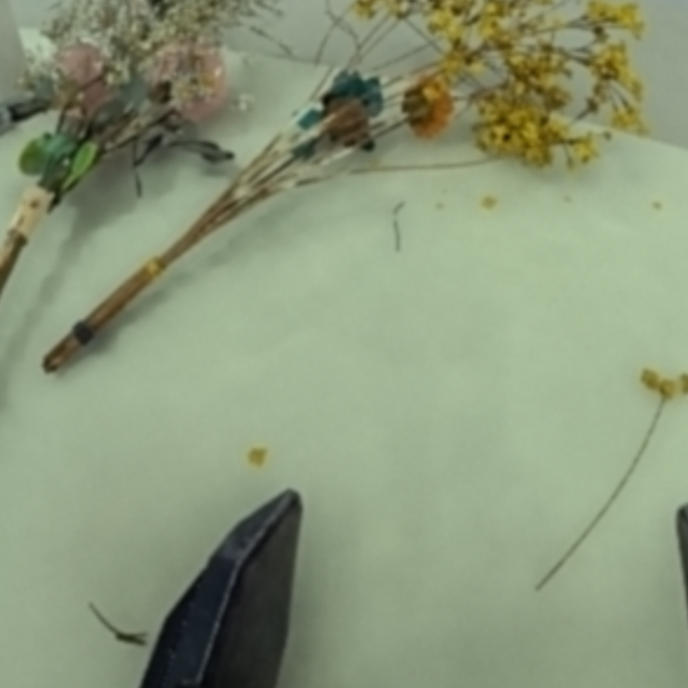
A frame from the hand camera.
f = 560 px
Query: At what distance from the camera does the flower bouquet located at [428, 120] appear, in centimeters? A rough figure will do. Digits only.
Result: 24
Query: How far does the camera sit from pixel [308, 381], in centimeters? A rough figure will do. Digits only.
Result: 18
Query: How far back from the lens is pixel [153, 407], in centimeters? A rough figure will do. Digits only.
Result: 17
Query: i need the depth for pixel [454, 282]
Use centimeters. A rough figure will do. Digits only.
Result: 20
